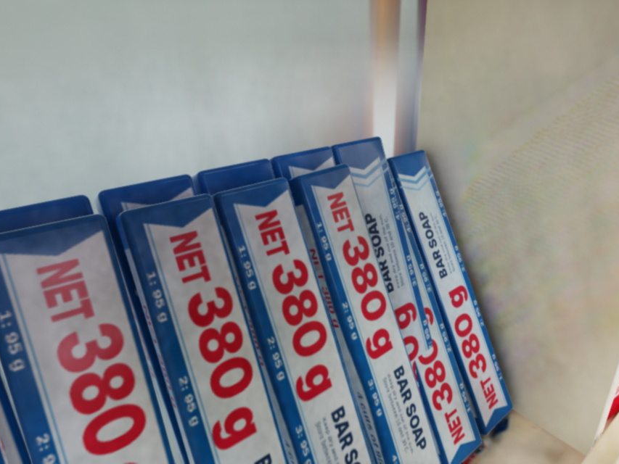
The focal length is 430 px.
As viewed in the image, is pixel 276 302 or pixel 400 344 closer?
pixel 276 302

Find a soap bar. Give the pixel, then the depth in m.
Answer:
(223, 393), 0.288 m

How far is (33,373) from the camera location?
23.7 centimetres

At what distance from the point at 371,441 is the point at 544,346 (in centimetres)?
21.7

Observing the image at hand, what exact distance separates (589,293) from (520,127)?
0.555 ft

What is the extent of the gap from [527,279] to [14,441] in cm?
44.0

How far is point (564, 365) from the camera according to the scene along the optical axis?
0.430m

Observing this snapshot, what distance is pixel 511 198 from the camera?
0.429 meters

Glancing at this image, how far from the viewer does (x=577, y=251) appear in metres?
0.389

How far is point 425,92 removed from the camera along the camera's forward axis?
479 mm

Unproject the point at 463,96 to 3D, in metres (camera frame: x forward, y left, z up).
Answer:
(0.443, -0.161, 0.142)

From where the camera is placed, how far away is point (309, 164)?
37.0 centimetres

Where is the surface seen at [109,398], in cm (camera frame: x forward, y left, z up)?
(25.5, 11.5, -9.6)

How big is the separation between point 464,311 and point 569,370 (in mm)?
116

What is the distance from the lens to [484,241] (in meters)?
0.469

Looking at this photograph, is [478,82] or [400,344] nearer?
[400,344]

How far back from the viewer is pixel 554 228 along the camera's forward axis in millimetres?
401

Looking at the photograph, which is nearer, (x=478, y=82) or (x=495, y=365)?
(x=478, y=82)
